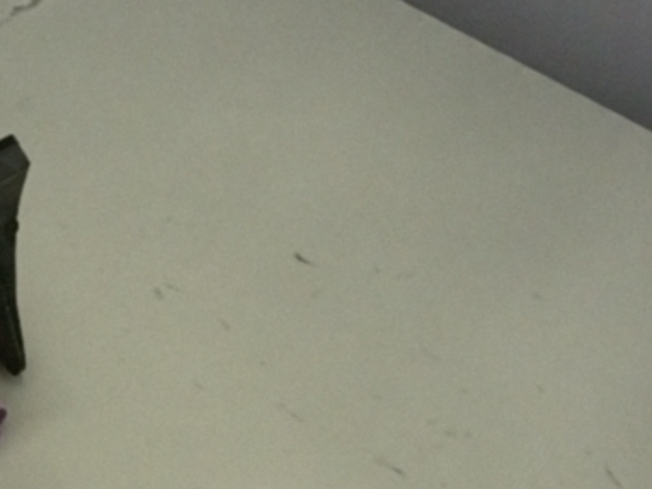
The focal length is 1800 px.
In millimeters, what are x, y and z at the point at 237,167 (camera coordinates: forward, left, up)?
(1000, 49, 43)

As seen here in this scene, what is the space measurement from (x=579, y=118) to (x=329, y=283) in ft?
0.679

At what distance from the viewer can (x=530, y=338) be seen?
0.920 m

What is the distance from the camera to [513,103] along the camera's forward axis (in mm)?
1059

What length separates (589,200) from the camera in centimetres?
100.1

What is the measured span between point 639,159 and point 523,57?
131mm

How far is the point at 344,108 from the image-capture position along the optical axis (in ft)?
3.427

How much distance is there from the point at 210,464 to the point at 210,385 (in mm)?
50

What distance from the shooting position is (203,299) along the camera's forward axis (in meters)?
0.923

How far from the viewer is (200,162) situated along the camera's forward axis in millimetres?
1000

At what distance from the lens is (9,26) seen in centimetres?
107.9

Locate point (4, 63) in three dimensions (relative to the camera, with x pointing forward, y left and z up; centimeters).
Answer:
(105.2, 19.0, 10.7)

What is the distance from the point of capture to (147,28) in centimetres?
108.7

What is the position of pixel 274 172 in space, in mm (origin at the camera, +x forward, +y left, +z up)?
(999, 28, 40)

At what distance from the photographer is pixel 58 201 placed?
38.12 inches
